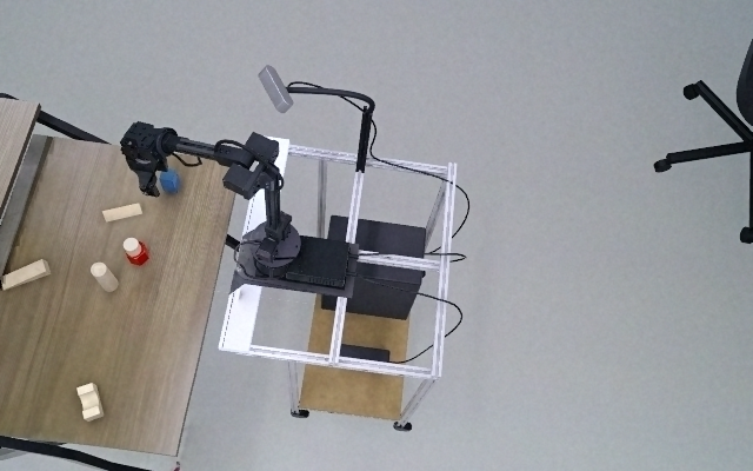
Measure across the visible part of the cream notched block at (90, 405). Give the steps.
True size ≈ 6.5 cm
Opposite edges: (86, 385), (94, 419)
Size in the image = √((94 − 86)² + (419 − 385)²) = 35 px
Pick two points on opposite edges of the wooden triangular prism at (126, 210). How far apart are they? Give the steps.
True size ≈ 7.6 cm
Opposite edges: (104, 216), (140, 208)
Size in the image = √((140 − 104)² + (216 − 208)²) = 37 px
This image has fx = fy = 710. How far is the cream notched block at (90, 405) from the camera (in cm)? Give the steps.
Depth = focal length × true size / size in the image = 710 × 6.5 / 35 = 131.9 cm
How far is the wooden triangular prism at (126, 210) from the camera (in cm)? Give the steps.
Depth = focal length × true size / size in the image = 710 × 7.6 / 37 = 145.8 cm
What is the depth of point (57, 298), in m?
1.41
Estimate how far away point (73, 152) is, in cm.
154.4
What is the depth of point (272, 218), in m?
1.28
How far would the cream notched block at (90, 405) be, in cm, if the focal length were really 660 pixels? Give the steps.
Depth = focal length × true size / size in the image = 660 × 6.5 / 35 = 122.6 cm
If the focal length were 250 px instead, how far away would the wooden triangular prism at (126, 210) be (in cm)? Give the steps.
Depth = focal length × true size / size in the image = 250 × 7.6 / 37 = 51.4 cm
